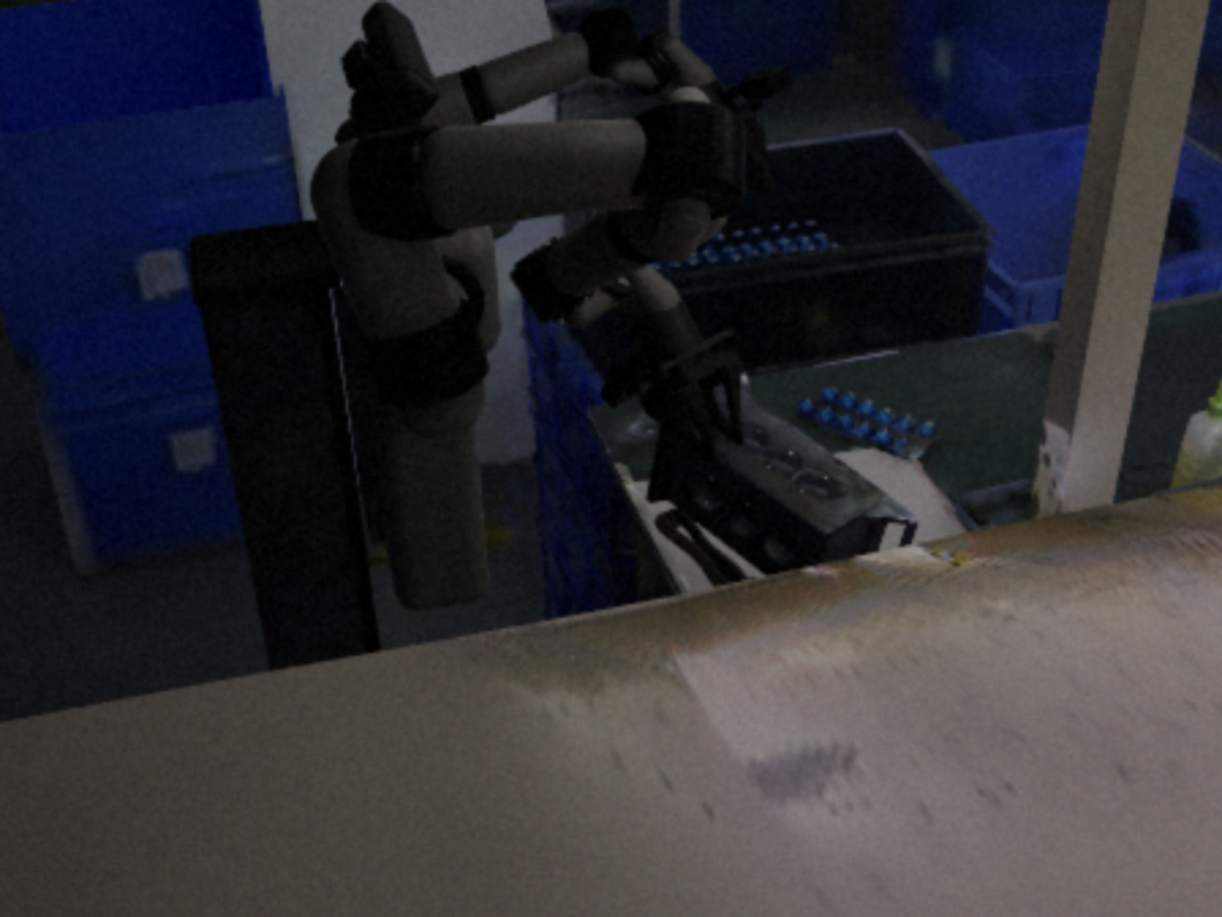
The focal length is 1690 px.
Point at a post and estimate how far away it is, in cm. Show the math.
Pixel: (1128, 151)
Edge pixels: (1080, 181), (1172, 197)
Size in the image = sqrt((1172 - 1080)^2 + (197 - 181)^2) = 93 px
Actual size ≈ 5.8 cm
Distance from the camera = focal length * actual size / size in the image = 1690 * 5.8 / 93 = 105.4 cm
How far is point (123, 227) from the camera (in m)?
2.784
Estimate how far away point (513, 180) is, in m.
1.264
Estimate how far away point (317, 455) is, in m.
1.569
